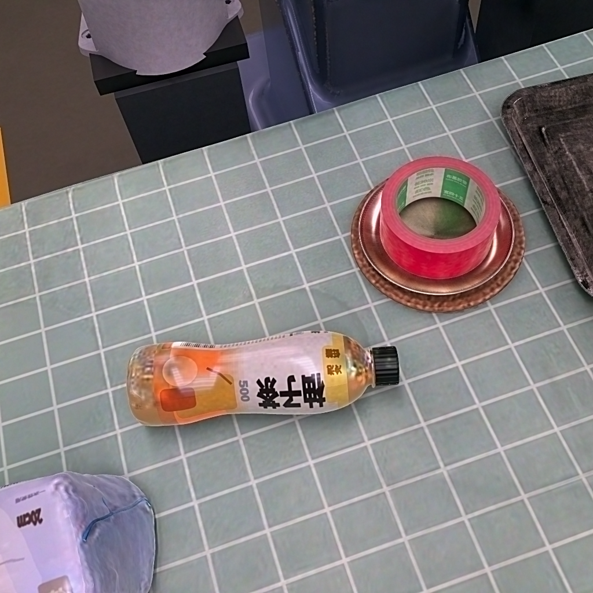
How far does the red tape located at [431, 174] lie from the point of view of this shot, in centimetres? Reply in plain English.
The red tape located at [431, 174] appears at a camera distance of 62.0 cm.
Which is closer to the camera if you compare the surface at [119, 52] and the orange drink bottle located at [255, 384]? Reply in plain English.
Of the surface at [119, 52] and the orange drink bottle located at [255, 384], the one in front from the camera's view is the orange drink bottle located at [255, 384].
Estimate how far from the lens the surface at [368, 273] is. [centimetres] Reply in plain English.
The depth of the surface at [368, 273] is 62.1 cm.
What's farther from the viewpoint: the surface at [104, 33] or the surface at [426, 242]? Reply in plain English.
Of the surface at [104, 33] and the surface at [426, 242], the more distant from the viewpoint is the surface at [104, 33].
